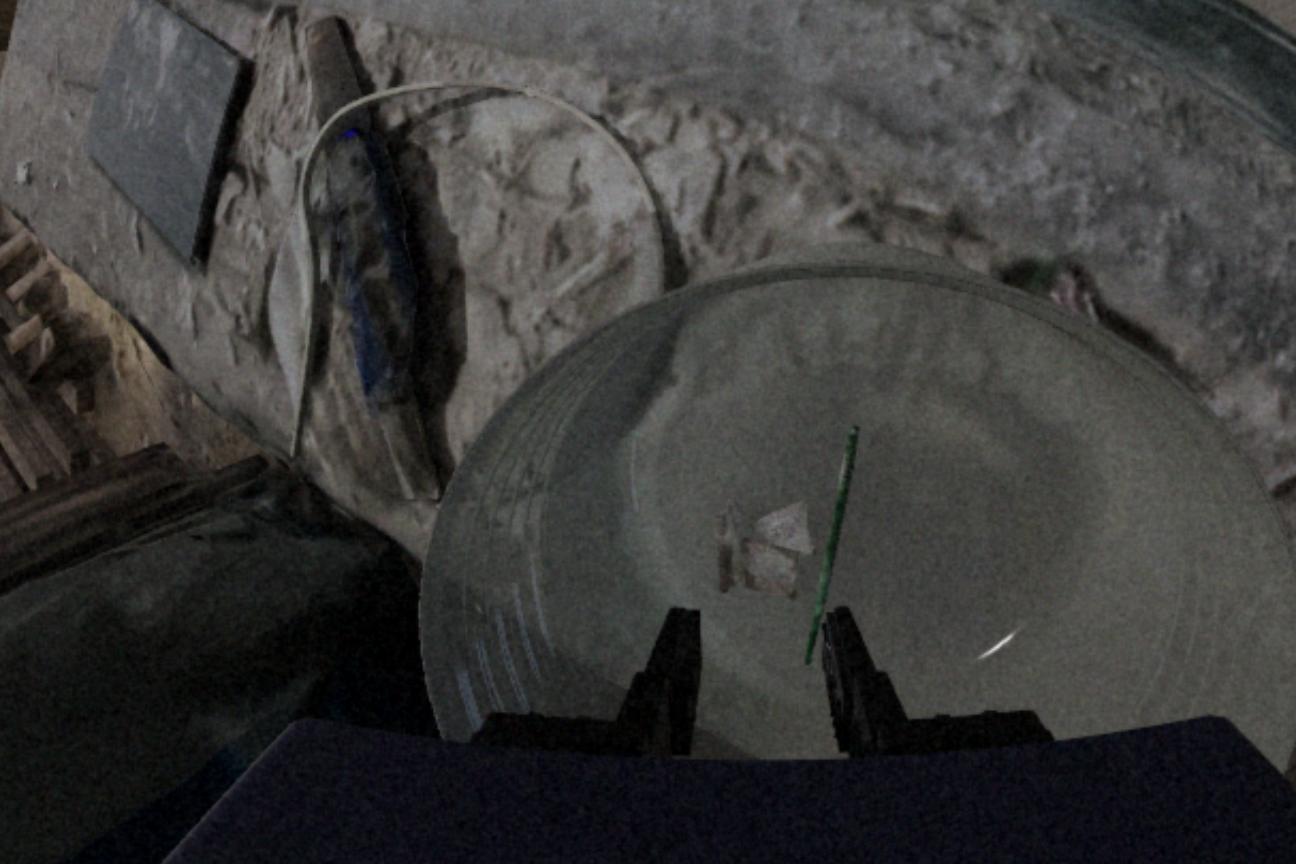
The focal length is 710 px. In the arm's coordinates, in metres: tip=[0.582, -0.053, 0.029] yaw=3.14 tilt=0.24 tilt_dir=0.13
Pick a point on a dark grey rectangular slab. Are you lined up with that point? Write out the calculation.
Dark grey rectangular slab: pixel (191, 97)
Spot straight below the gripper: (815, 518)
Offset right in the picture ≈ -0.344 m
Offset up in the picture ≈ 0.203 m
Picture right, in the arm's axes = (cos(yaw), sin(yaw)) = (cos(3.14), sin(3.14)) = (-1.000, 0.002)
Picture up, in the arm's axes = (-sin(yaw), cos(yaw)) = (-0.002, -1.000)
Move = offset right · picture right + offset up · picture up = -0.344 · (-1.000, 0.002) + 0.203 · (-0.002, -1.000) = (0.344, -0.204) m
Target = tip + move = (0.582, -0.053) + (0.344, -0.204) = (0.926, -0.257) m
Distance to move = √(0.344² + (-0.204)²) = 0.400 m
Lined up (within 0.02 m)? 0.400 ≥ 0.02, so no
